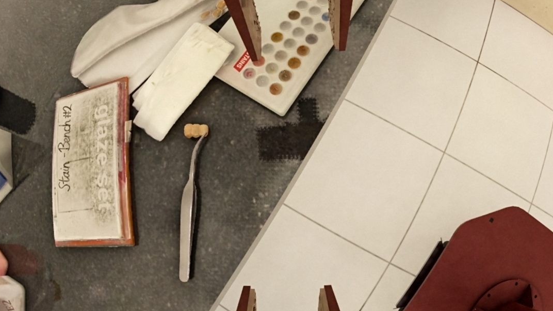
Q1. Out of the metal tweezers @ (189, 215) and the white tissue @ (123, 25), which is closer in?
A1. It looks like the metal tweezers is nearer.

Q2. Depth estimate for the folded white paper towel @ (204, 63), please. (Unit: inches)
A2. It's roughly 10.2 in from the lens.

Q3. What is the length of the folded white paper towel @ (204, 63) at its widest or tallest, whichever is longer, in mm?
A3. Roughly 107 mm.

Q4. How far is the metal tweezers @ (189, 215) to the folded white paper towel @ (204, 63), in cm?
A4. Roughly 12.4 cm.

